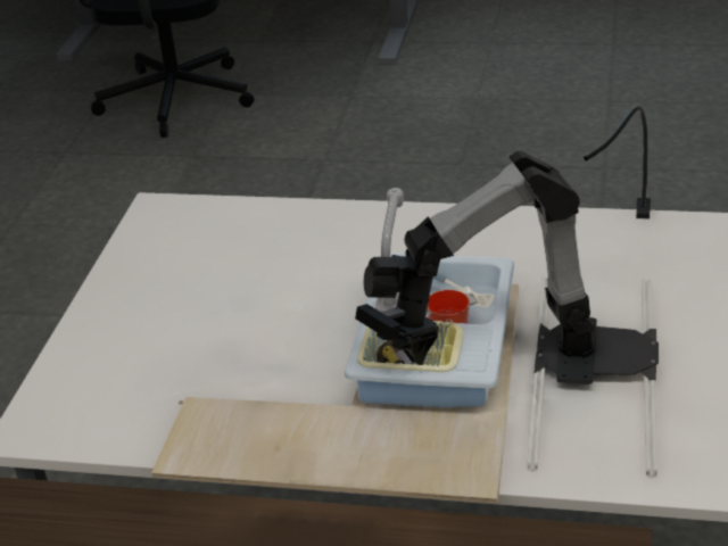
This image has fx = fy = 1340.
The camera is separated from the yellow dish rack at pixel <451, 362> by 2.49 meters.
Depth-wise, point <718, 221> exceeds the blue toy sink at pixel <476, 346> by 0.48 meters.
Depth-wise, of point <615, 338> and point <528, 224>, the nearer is point <615, 338>.
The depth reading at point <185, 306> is 2.88 meters.
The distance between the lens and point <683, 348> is 2.64 meters.
